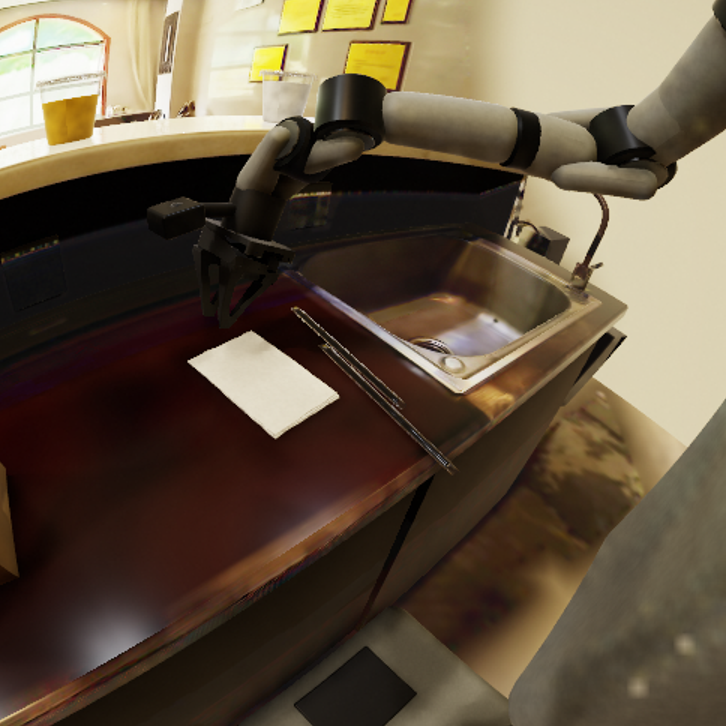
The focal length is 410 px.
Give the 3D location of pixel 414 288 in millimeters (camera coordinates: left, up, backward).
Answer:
(-125, 183, -1000)

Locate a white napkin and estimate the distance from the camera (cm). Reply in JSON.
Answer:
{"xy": [299, 392], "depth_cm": 40.9}

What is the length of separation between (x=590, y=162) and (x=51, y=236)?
63.9cm

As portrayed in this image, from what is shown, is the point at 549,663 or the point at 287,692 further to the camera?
the point at 287,692

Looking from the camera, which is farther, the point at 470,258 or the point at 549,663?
the point at 470,258

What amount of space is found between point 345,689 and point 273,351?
2.146 ft

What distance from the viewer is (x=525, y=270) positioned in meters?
0.891

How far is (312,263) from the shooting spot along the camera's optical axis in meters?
0.730

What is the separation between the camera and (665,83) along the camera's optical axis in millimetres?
233

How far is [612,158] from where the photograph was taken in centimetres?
31.1

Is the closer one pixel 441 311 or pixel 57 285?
pixel 57 285

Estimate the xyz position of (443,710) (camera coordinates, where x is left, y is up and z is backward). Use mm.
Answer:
(-151, -680, -597)

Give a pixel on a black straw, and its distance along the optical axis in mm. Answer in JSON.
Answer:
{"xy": [387, 393], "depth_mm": 428}

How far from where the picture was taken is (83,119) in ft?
1.108

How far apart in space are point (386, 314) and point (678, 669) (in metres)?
0.897

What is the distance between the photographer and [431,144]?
339 millimetres

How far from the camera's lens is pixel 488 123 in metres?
0.318

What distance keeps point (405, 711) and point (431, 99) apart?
946mm

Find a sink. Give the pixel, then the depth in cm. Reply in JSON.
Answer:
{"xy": [359, 273], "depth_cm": 83.4}

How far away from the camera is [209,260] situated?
406 millimetres
